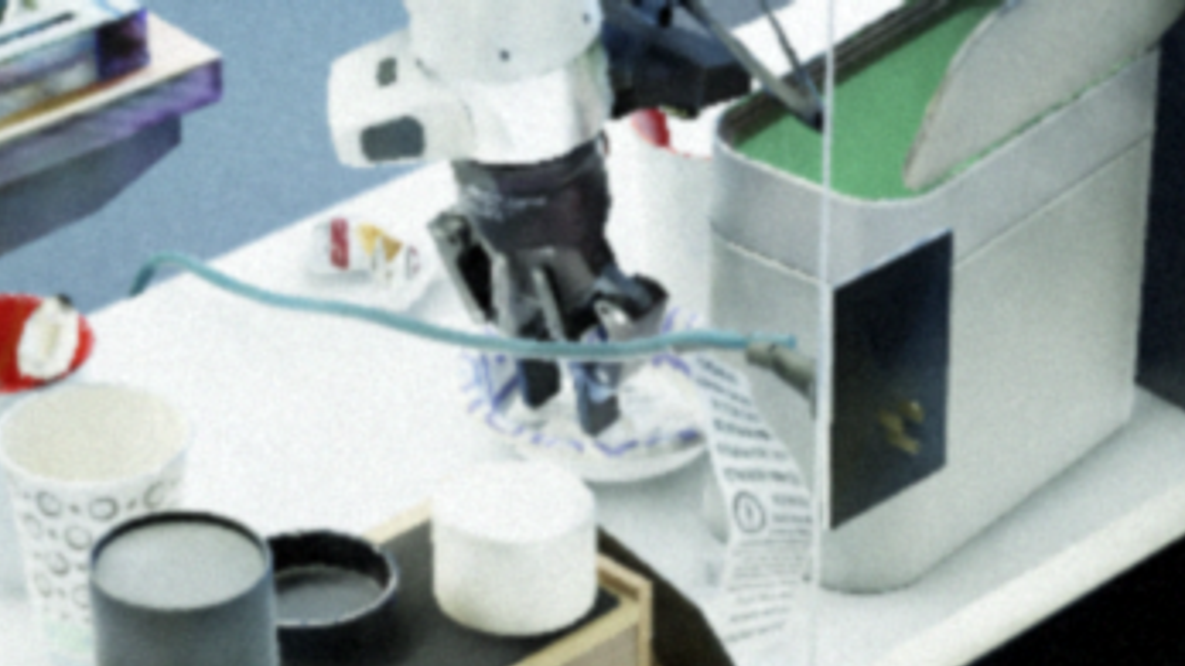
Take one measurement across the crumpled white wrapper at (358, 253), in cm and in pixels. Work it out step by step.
Actual size ≈ 6.9 cm
Opposite edges: (311, 232), (426, 285)
Size in the image = √((426 - 311)² + (285 - 232)²) = 127 px
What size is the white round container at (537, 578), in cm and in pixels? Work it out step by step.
Actual size ≈ 6.2 cm
Opposite edges: (433, 548), (594, 548)
Size in the image = 594 - 433 = 161 px
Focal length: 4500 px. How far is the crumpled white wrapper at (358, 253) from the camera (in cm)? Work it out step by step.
Distance from the camera = focal length × actual size / size in the image = 4500 × 6.9 / 127 = 244.5 cm
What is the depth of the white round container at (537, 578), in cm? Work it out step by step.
Distance from the camera = focal length × actual size / size in the image = 4500 × 6.2 / 161 = 173.3 cm
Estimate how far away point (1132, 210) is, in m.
2.195
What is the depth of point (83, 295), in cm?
400.9
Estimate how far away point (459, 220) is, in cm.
218.0
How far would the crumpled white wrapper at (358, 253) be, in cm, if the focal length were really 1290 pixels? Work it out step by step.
Distance from the camera = focal length × actual size / size in the image = 1290 × 6.9 / 127 = 70.1 cm
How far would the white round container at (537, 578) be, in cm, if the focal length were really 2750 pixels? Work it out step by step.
Distance from the camera = focal length × actual size / size in the image = 2750 × 6.2 / 161 = 105.9 cm
